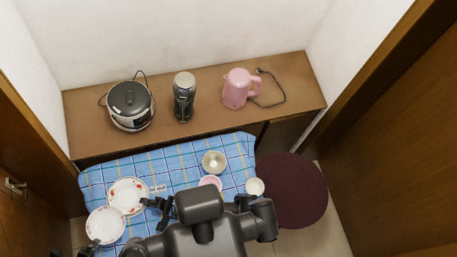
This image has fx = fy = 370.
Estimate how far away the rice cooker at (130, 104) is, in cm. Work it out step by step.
Physical size ≈ 25.9 cm
Edges: (119, 82), (142, 128)
Size in pixels = √((142 − 119)² + (128 − 82)²) = 51 px
Depth = focal length × physical size / size in pixels = 370 × 25.9 / 51 = 187.9 cm
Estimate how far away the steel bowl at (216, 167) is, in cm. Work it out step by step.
Physical size ≈ 12.9 cm
Edges: (214, 150), (214, 174)
Size in pixels = 174 − 150 = 24 px
Depth = focal length × physical size / size in pixels = 370 × 12.9 / 24 = 198.9 cm
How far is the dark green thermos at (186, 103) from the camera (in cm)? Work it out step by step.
Physical size ≈ 10.2 cm
Edges: (174, 103), (194, 104)
Size in pixels = √((194 − 174)² + (104 − 103)²) = 20 px
Depth = focal length × physical size / size in pixels = 370 × 10.2 / 20 = 188.7 cm
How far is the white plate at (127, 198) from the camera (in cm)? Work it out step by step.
Physical size ≈ 18.0 cm
Edges: (112, 185), (142, 205)
Size in pixels = √((142 − 112)² + (205 − 185)²) = 36 px
Depth = focal length × physical size / size in pixels = 370 × 18.0 / 36 = 185.0 cm
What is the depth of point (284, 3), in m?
1.87
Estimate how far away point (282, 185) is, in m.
2.11
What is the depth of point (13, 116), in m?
1.23
